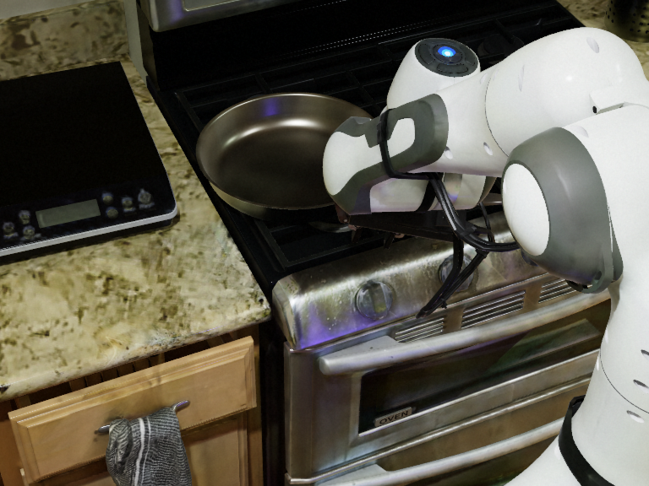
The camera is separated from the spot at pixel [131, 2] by 6 feet.
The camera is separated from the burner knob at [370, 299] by 5 feet.
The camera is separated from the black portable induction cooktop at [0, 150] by 5 feet.
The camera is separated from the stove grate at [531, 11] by 7 feet.
